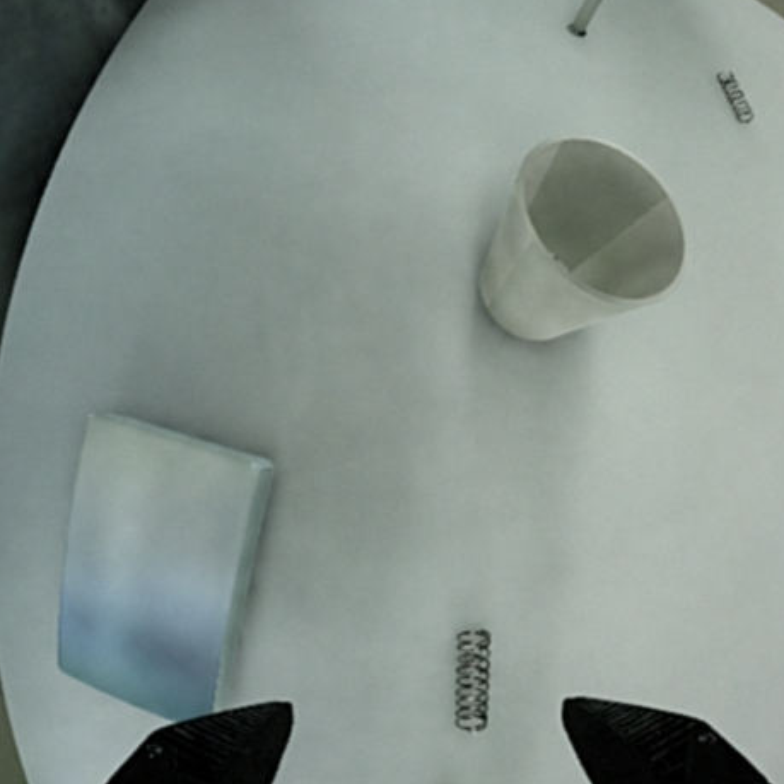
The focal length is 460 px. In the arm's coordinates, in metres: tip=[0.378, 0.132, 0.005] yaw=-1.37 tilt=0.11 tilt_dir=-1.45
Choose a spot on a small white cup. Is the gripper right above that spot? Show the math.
Small white cup: pixel (564, 198)
Spot straight below the gripper: (413, 646)
Gap right in the image: about 0.060 m
Gap up in the image: about 0.198 m
Image right, in the arm's axes = (cos(yaw), sin(yaw)) = (cos(-1.37), sin(-1.37)) = (0.199, -0.980)
Image up, in the arm's axes = (-sin(yaw), cos(yaw)) = (0.980, 0.199)
Move = gap right * image right + gap up * image up = 0.060 * (0.199, -0.980) + 0.198 * (0.980, 0.199) = (0.206, -0.019) m
Target = tip + move = (0.378, 0.132) + (0.206, -0.019) = (0.584, 0.113) m
Length of the move = sqrt(0.206^2 + (-0.019)^2) = 0.207 m
Lined up (within 0.02 m)? 0.207 >= 0.02, so no
